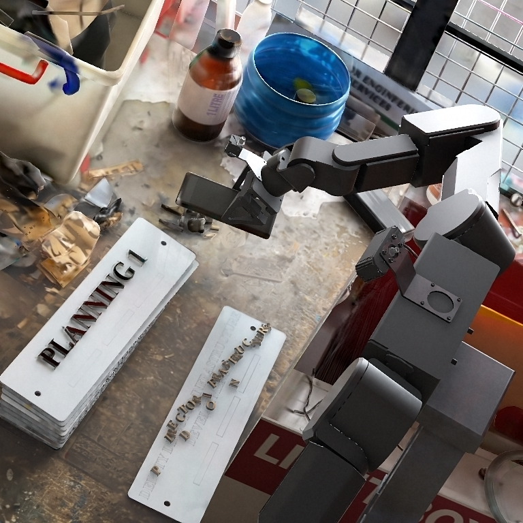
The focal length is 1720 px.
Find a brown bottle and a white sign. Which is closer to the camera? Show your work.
Brown bottle: pixel (208, 77), depth ≈ 301.9 cm
White sign: pixel (59, 343), depth ≈ 264.2 cm
Compare the depths: 264.2 < 301.9
Answer: white sign
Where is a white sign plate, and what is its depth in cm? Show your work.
Position in the image: (180, 485)
Edge pixels: (175, 400), (241, 432)
Apparent size = √((241 − 175)² + (432 − 400)²) = 73 px
Physical size ≈ 11.7 cm
Distance from the camera = focal length × physical size / apparent size = 1720 × 11.7 / 73 = 275.7 cm
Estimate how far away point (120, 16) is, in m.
3.283
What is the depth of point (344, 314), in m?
3.543
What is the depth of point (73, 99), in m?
2.781
